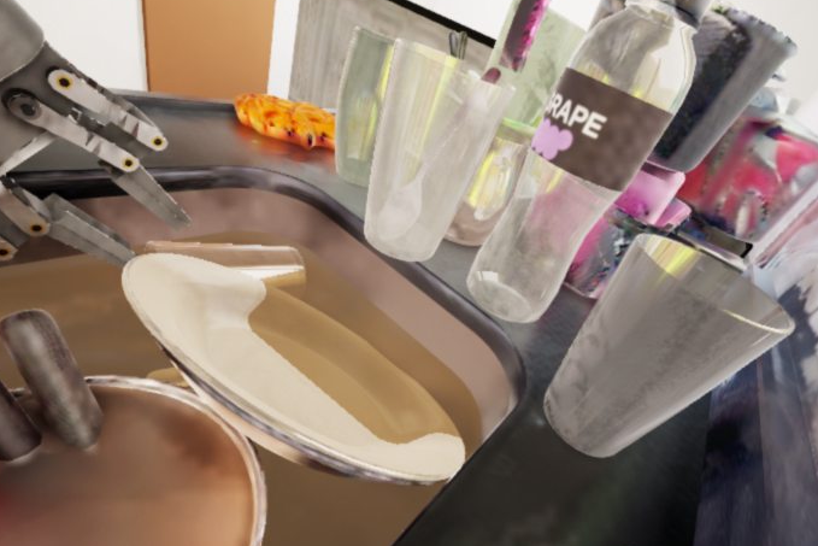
Please estimate the real-world length of the dark handled utensil @ column 34, row 329, taking its longest visible dimension. [meters] Answer in a sentence.

The maximum extent of the dark handled utensil @ column 34, row 329 is roughly 0.059 metres.

Tell me how long the clear drinking glass @ column 423, row 192 is, end to end. [meters] Answer in a sentence.

The overall length of the clear drinking glass @ column 423, row 192 works out to 0.149 metres.

Ranking the oval dish @ column 199, row 327 and the dark handled utensil @ column 34, row 329 by distance from the camera, which comes out farther? Answer in a sentence.

Of the oval dish @ column 199, row 327 and the dark handled utensil @ column 34, row 329, the more remote from the camera is the oval dish.

How wide is the clear drinking glass @ column 423, row 192 where the fingers would close on it? [meters] Answer in a sentence.

In reality, the clear drinking glass @ column 423, row 192 is 0.072 metres wide.

How far away from the viewer does the clear plastic drink bottle @ column 598, row 151 sit? [meters] Answer in a sentence.

The depth of the clear plastic drink bottle @ column 598, row 151 is 0.216 metres.

is the clear plastic drink bottle @ column 598, row 151 over 0.04 metres wide
Yes or no?

Yes

Give me the range from the camera to the clear drinking glass @ column 423, row 192. [meters] Answer in a sentence.

In camera coordinates, the clear drinking glass @ column 423, row 192 has a depth of 0.268 metres.

